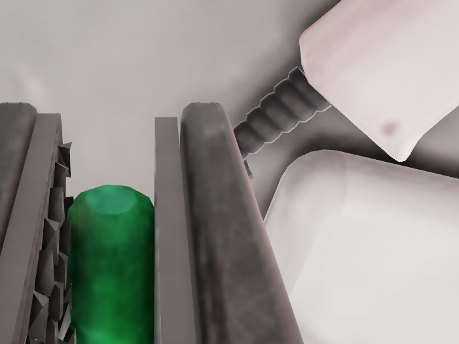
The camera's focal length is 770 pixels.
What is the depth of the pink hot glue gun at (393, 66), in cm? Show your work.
True size ~ 2.9 cm
Edges: (339, 2), (439, 120)
Size in the image = sqrt((439 - 339)**2 + (120 - 2)**2) = 155 px
Depth = focal length * true size / size in the image = 770 * 2.9 / 155 = 14.4 cm
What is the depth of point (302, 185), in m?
0.158
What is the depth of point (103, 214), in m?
0.068
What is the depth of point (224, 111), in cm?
6.9
